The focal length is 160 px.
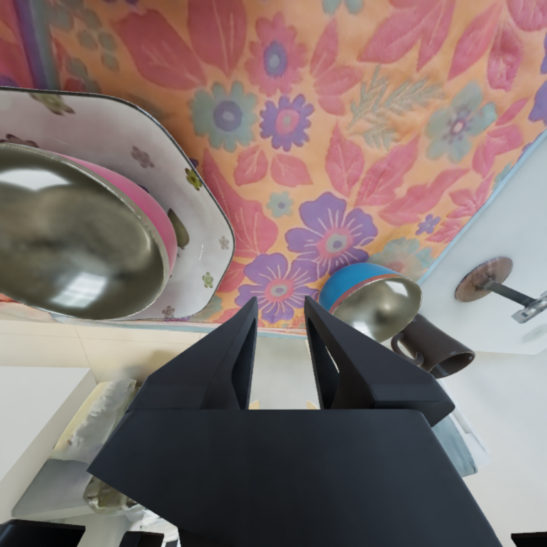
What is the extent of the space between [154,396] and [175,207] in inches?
6.70

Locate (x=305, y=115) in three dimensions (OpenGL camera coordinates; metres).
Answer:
(0.029, 0.139, -0.145)

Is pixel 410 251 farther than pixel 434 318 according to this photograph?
No

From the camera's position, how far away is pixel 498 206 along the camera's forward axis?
9.04 inches

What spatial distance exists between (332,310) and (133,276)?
21.7 cm

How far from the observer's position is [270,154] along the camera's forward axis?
0.15m

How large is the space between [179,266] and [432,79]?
0.990 ft

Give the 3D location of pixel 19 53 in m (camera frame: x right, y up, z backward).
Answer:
(-0.164, 0.143, -0.106)

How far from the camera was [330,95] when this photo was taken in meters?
0.14

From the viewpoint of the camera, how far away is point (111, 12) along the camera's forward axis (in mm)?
106

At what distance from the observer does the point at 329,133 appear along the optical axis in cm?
15.3

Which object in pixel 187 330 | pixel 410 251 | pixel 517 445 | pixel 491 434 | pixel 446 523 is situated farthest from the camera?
pixel 491 434

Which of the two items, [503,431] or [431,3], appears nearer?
[431,3]

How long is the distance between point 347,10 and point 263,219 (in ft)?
0.52

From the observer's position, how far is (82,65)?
0.11m

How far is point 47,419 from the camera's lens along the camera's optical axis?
1044mm

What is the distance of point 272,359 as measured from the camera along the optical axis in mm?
508
